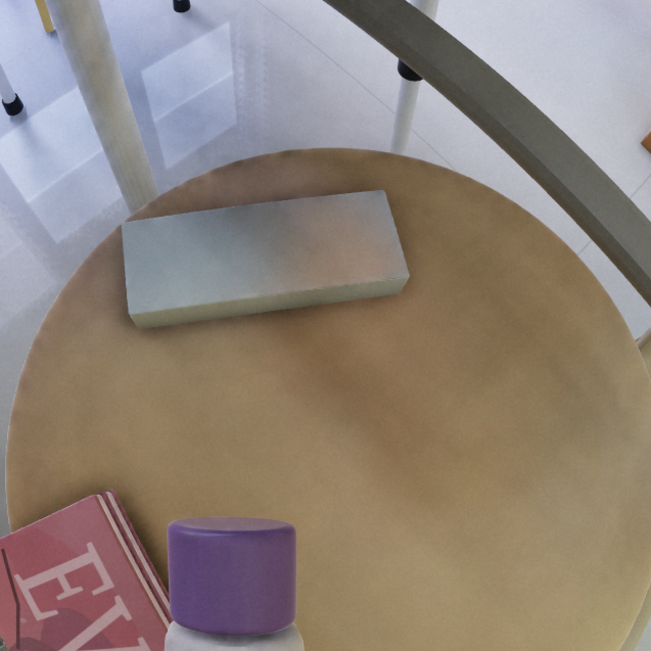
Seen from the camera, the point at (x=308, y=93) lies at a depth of 77 centimeters.
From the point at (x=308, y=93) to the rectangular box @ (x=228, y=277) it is 63 centimeters.
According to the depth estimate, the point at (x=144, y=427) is 22 centimeters from the camera.
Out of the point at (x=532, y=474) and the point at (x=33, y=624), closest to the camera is the point at (x=33, y=624).
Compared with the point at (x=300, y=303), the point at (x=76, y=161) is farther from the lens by 47 centimeters.
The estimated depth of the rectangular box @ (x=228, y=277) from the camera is 22 centimeters.
